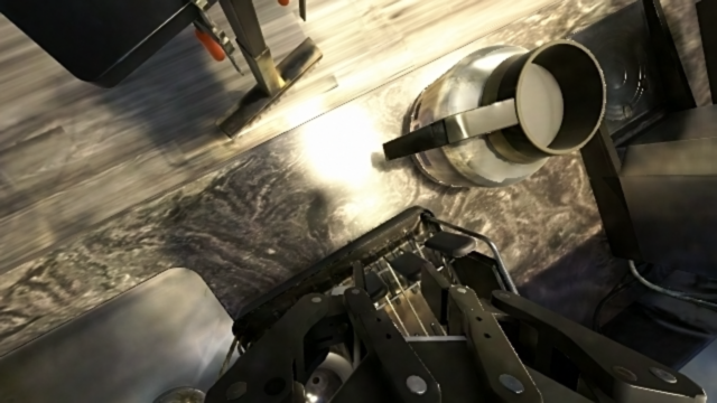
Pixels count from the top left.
> Where along the depth axis is the spot at x=14, y=245, counting from the camera? A rough figure will do.
The depth is 0.97 m.
> Where along the depth axis is the steel pot at x=542, y=91, counting from the camera? A rough figure will do.
The depth is 0.29 m.
> Where along the depth axis is the spot at x=191, y=245, counting from the camera? A rough figure will do.
The depth is 0.31 m.
> Where along the depth axis is the spot at x=407, y=289, counting from the camera? A rough figure will do.
The depth is 0.31 m.
> Where along the depth axis is the spot at x=462, y=130, counting from the camera? A rough figure will do.
The depth is 0.19 m.
> Where along the depth axis is the spot at x=661, y=394, counting from the camera? A rough figure will do.
The depth is 0.06 m.
> Which one is more in the foreground, the spot at x=519, y=127 or the spot at x=104, y=185?
The spot at x=519, y=127 is closer to the camera.
